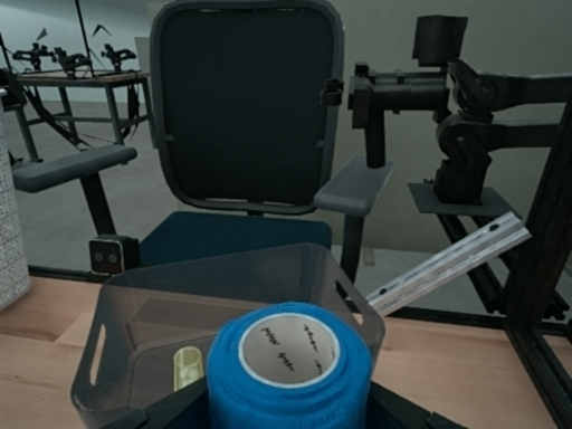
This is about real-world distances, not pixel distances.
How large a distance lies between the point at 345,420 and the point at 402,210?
1977mm

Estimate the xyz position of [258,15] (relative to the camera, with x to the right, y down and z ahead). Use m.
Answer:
(-0.068, -0.496, 0.862)

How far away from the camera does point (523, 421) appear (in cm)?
26.2

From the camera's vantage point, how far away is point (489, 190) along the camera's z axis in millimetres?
617

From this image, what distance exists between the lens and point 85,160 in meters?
0.720

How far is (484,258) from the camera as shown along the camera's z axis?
0.313m

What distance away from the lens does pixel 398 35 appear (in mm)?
1589

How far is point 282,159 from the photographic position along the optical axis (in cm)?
92.5

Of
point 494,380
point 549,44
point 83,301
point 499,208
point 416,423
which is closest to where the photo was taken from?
point 416,423

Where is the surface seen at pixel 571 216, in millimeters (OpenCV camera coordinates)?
(228, 1, 277)

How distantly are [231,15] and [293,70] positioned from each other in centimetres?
21.0

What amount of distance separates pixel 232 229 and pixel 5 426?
69.0cm

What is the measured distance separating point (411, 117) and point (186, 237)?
52.56 inches

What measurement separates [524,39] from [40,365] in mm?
1970

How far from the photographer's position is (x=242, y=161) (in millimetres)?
952

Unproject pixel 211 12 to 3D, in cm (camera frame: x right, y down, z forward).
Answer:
(-18.8, -51.0, 87.5)

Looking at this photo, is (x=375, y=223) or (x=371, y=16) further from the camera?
(x=375, y=223)

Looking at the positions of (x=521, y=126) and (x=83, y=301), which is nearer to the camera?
(x=83, y=301)

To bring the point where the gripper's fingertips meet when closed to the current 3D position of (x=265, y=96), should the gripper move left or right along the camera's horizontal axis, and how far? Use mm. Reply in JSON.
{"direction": "left", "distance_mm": 54}

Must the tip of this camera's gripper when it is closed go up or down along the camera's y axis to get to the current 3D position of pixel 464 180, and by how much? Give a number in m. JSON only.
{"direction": "up", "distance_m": 0.109}

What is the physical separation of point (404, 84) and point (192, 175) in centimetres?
65.4

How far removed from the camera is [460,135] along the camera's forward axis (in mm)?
508

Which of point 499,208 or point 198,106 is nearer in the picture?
point 499,208

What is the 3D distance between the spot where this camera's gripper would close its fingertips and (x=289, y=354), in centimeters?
0.8

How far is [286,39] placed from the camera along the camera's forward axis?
33.75 inches

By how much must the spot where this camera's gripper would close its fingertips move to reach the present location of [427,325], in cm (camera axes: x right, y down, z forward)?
(14.3, 5.8, 23.8)

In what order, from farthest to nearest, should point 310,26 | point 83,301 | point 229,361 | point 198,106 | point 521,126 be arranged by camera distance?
point 198,106 → point 310,26 → point 521,126 → point 83,301 → point 229,361
